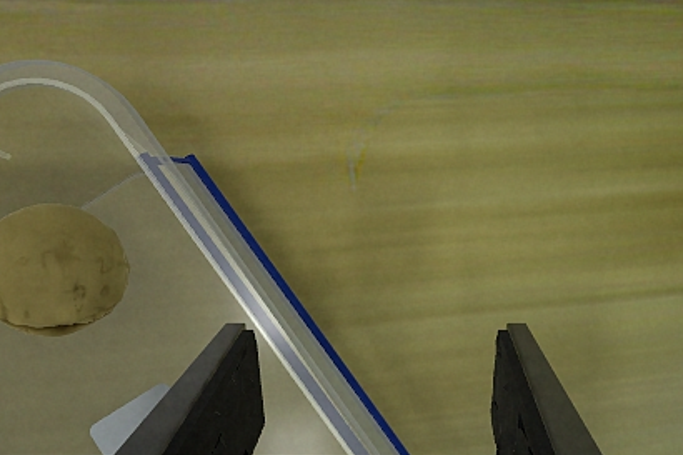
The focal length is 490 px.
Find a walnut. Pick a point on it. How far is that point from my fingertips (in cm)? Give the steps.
Where the fingertips would meet: at (376, 377), depth: about 10.4 cm
Walnut: at (14, 265), depth: about 13.1 cm
Ahead = object depth - fingertip depth = 13.1 - 10.4 = 2.7 cm
Right of the fingertips: about -9.9 cm
Down from the fingertips: about -2.3 cm
Straight-line distance = sqrt(ahead^2 + right^2 + down^2) = sqrt(2.7^2 + (-9.9)^2 + (-2.3)^2) = 10.5 cm
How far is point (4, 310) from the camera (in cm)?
13.4
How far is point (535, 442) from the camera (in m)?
0.069
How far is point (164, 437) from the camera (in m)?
0.069
